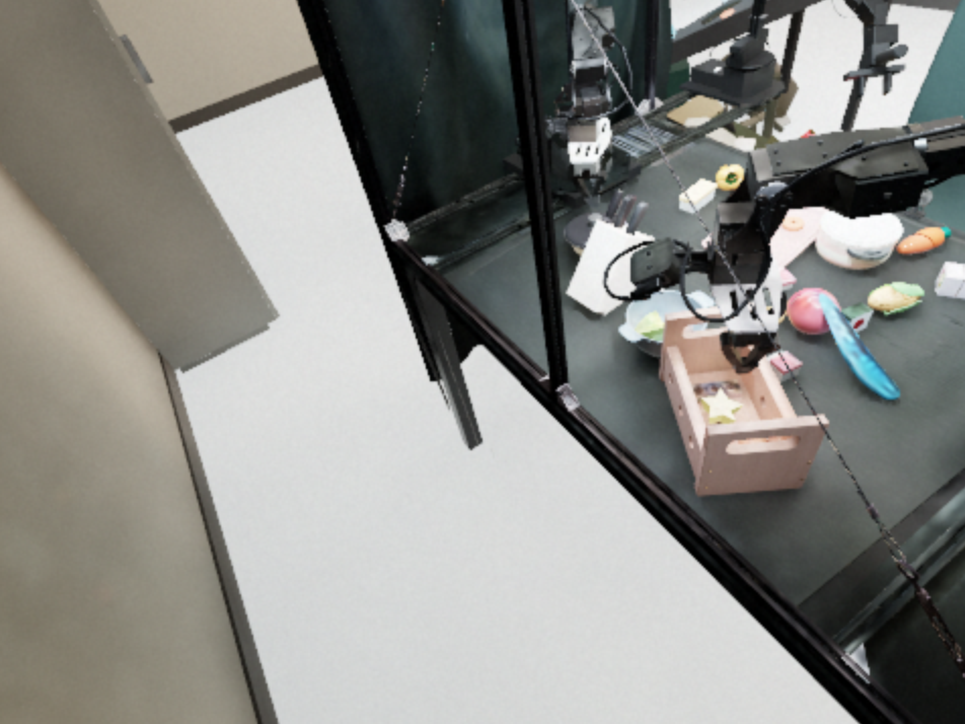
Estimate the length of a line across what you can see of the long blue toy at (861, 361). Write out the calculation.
Physical size ~ 15.3 cm
Endpoints: (821, 307), (891, 401)
Apparent size = sqrt((891 - 821)**2 + (401 - 307)**2) = 117 px
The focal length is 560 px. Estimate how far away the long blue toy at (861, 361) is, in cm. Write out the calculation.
Depth = focal length * physical size / apparent size = 560 * 15.3 / 117 = 73.2 cm
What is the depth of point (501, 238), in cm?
116.9
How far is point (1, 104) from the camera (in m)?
1.509
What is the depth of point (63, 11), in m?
1.474
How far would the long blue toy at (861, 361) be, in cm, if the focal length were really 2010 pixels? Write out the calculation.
Depth = focal length * physical size / apparent size = 2010 * 15.3 / 117 = 262.8 cm
